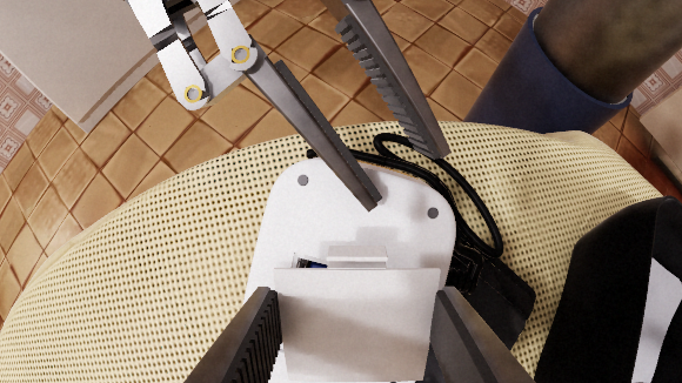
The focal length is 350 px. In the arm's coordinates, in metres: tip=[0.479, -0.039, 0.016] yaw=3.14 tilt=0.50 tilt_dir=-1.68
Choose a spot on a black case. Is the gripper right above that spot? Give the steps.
Black case: pixel (597, 280)
Where the gripper would land: (348, 313)
Offset right in the image ≈ 0.157 m
Offset up in the image ≈ 0.012 m
Image right, in the arm's axes = (cos(yaw), sin(yaw)) = (cos(3.14), sin(3.14)) = (-1.000, 0.002)
Image up, in the arm's axes = (-sin(yaw), cos(yaw)) = (-0.002, -1.000)
Move = offset right × image right + offset up × image up = 0.157 × (-1.000, 0.002) + 0.012 × (-0.002, -1.000) = (-0.157, -0.012) m
New position = tip + move = (0.479, -0.039) + (-0.157, -0.012) = (0.322, -0.051) m
Length of the move = √((-0.157)² + (-0.012)²) = 0.157 m
Lined up (within 0.02 m)? 0.157 ≥ 0.02, so no
